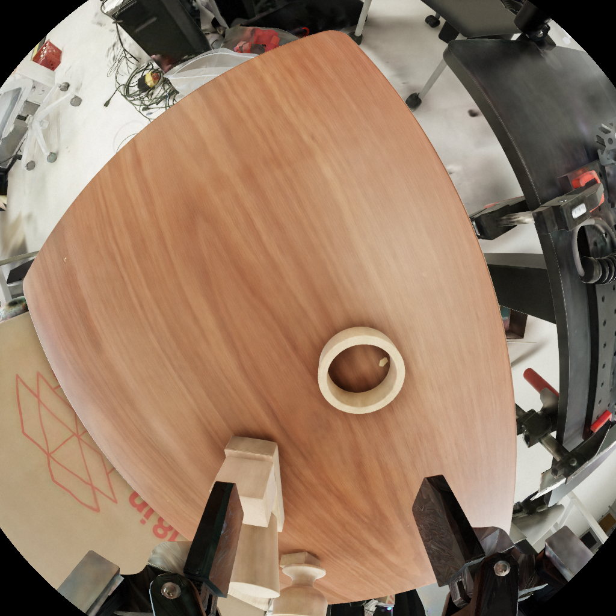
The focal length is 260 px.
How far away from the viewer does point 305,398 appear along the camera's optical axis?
13.5 cm

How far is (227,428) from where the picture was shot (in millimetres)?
144

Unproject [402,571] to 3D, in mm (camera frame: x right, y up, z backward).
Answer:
(112, -313, -180)

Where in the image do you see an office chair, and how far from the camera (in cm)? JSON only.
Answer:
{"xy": [53, 159], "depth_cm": 80.3}

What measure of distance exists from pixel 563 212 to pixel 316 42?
17.2 centimetres

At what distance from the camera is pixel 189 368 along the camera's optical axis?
0.452 ft

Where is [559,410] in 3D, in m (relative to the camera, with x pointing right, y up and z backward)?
(0.272, -0.111, -0.171)

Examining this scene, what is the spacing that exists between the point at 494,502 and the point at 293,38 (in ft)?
4.116

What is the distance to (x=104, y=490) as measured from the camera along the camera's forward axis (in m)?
0.156

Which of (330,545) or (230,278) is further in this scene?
(330,545)

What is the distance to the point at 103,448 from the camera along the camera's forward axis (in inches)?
6.59

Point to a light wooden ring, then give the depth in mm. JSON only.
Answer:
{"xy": [391, 384], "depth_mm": 117}

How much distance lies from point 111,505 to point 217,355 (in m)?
0.226

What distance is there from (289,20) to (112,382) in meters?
1.221

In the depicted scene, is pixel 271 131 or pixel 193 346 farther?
pixel 193 346

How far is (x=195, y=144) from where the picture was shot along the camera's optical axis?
0.368 feet

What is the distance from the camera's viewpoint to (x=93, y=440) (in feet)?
0.574

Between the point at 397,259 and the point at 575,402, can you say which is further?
the point at 575,402

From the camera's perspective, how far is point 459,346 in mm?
123
